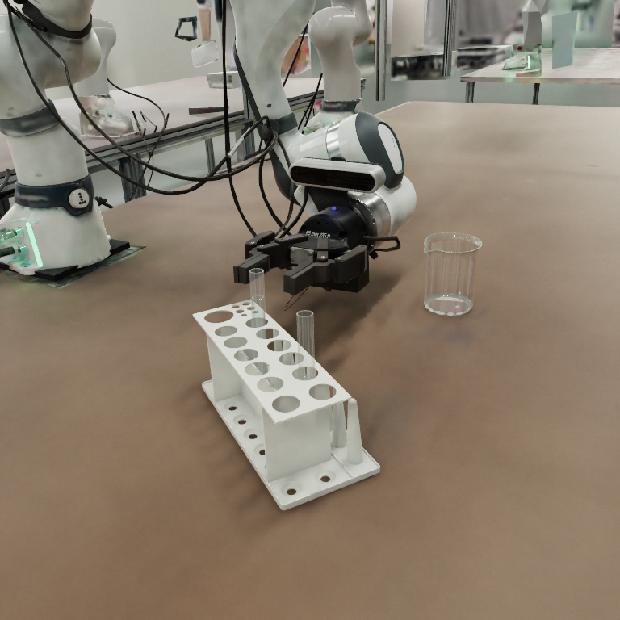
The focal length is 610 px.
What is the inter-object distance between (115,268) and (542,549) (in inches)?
32.02

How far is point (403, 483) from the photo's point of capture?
1.814 feet

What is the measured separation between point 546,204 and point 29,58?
3.274 ft

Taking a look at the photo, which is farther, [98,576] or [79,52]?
[79,52]

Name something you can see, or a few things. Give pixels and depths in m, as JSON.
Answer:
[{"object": "white rack", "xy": [298, 450], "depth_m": 0.554}, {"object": "clear test tube", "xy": [258, 317], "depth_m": 0.632}, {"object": "glass beaker", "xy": [451, 294], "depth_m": 0.826}]

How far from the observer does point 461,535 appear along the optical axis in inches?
19.52

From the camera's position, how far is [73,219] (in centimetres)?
100.5

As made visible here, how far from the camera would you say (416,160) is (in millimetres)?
1696

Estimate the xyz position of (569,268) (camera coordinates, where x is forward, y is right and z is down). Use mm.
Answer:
(977, 415, -67)

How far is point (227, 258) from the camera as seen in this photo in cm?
107.3

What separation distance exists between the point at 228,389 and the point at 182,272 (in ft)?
1.322

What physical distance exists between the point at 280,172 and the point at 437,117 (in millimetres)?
1626

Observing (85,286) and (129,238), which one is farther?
(129,238)

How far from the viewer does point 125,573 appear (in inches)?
18.69

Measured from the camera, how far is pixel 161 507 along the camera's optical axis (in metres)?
0.537

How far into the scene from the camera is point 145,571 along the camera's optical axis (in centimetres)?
47.6

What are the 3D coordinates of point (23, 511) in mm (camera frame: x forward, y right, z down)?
(539, -253, 178)

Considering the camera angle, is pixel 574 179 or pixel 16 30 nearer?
pixel 16 30
